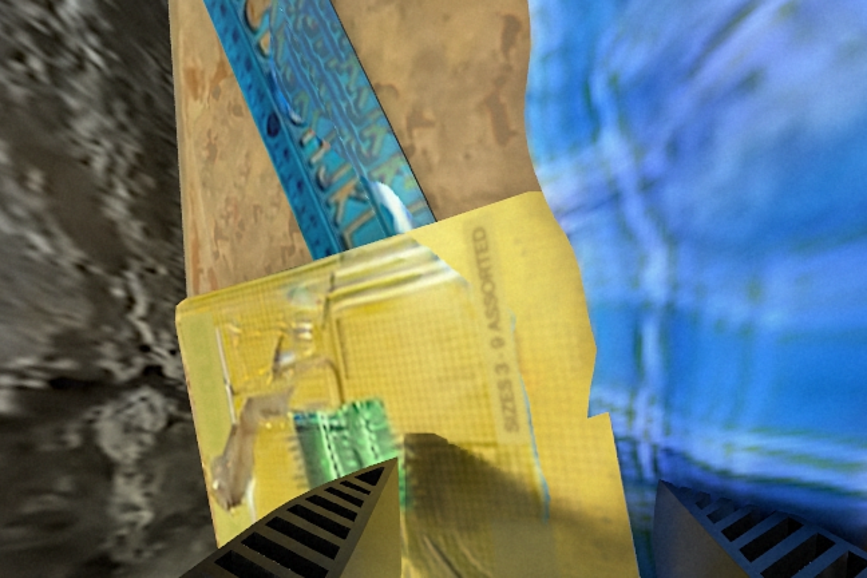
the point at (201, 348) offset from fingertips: Left by 9 cm, up by 2 cm, forward by 4 cm.
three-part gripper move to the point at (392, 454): Left by 3 cm, up by 0 cm, forward by 1 cm.
